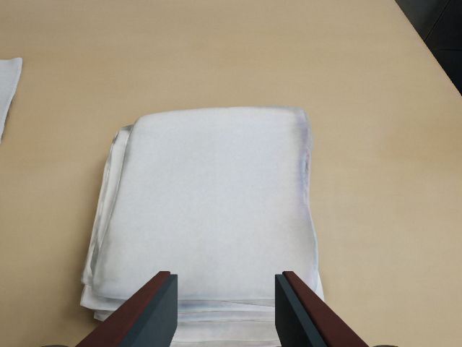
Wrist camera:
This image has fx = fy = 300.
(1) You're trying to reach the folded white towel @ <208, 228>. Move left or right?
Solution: Left, as far as I can tell.
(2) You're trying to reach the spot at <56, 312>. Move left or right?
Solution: Left, as far as I can tell.
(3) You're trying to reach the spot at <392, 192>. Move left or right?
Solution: Right, as far as I can tell.
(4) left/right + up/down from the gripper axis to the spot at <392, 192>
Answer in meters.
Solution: Move the gripper 0.169m to the right and 0.037m up.
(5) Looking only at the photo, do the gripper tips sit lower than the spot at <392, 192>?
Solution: Yes.
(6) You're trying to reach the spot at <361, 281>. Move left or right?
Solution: Right, as far as I can tell.
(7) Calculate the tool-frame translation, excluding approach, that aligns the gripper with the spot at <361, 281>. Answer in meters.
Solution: Aligning the claw with the spot at <361, 281> in gripper coordinates takes 0.113m to the right and 0.038m down.
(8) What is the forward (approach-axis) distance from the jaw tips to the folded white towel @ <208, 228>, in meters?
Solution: About 0.100m, forward only.
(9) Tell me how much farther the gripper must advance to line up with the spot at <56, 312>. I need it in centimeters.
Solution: About 11.8cm along the axis.
